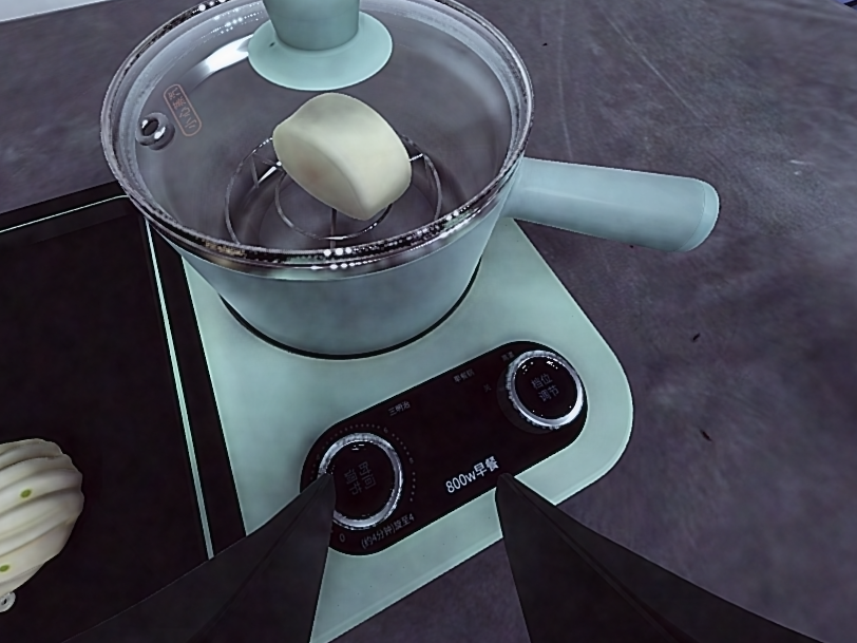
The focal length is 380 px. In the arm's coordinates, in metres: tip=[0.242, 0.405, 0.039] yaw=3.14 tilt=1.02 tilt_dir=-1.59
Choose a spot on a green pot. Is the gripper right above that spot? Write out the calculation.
Green pot: at (270, 300)
Going straight down, the gripper lands at: (408, 485)
Offset right in the picture ~ -0.049 m
Offset up in the picture ~ 0.057 m
Picture right, in the arm's axes = (cos(yaw), sin(yaw)) = (cos(3.14), sin(3.14)) = (-1.000, 0.002)
Picture up, in the arm's axes = (-sin(yaw), cos(yaw)) = (-0.002, -1.000)
Move = offset right * picture right + offset up * picture up = -0.049 * (-1.000, 0.002) + 0.057 * (-0.002, -1.000) = (0.049, -0.057) m
New position = tip + move = (0.242, 0.405) + (0.049, -0.057) = (0.291, 0.348) m
Length of the move = sqrt(0.049**2 + (-0.057)**2) = 0.075 m
Lined up (within 0.02 m)? 0.075 >= 0.02, so no
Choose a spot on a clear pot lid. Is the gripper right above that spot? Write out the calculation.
Clear pot lid: at (402, 106)
Going straight down, the gripper lands at: (408, 485)
Offset right in the picture ~ -0.004 m
Offset up in the picture ~ 0.106 m
Picture right, in the arm's axes = (cos(yaw), sin(yaw)) = (cos(3.14), sin(3.14)) = (-1.000, 0.002)
Picture up, in the arm's axes = (-sin(yaw), cos(yaw)) = (-0.002, -1.000)
Move = offset right * picture right + offset up * picture up = -0.004 * (-1.000, 0.002) + 0.106 * (-0.002, -1.000) = (0.004, -0.106) m
New position = tip + move = (0.242, 0.405) + (0.004, -0.106) = (0.246, 0.299) m
Length of the move = sqrt(0.004**2 + (-0.106)**2) = 0.106 m
Lined up (within 0.02 m)? 0.106 >= 0.02, so no
